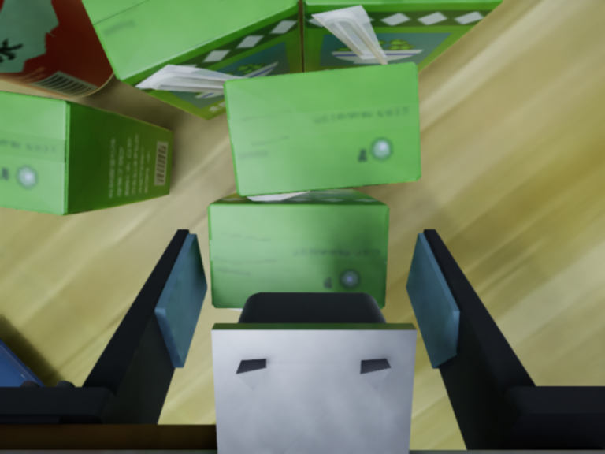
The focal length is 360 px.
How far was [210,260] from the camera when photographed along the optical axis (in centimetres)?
12.8

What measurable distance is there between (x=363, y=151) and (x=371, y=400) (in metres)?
0.088

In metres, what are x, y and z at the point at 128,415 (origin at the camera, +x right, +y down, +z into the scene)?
(-0.043, 0.046, 0.088)

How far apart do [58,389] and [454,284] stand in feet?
0.350

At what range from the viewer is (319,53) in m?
0.159

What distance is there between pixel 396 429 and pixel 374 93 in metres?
0.099

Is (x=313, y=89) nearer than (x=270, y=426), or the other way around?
(x=270, y=426)

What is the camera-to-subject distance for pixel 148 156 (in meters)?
0.186

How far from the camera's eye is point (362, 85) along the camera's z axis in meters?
0.117

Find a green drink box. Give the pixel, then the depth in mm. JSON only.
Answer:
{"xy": [64, 138], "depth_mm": 121}

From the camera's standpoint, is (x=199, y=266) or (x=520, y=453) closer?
(x=520, y=453)

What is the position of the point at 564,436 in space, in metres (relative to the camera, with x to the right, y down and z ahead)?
(0.058, 0.047, 0.080)

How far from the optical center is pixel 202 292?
142 mm

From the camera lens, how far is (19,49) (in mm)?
144

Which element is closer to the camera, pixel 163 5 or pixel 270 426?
pixel 270 426

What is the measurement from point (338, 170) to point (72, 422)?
9.7cm

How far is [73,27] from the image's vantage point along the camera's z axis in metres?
0.163

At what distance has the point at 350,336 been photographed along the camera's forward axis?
47 mm
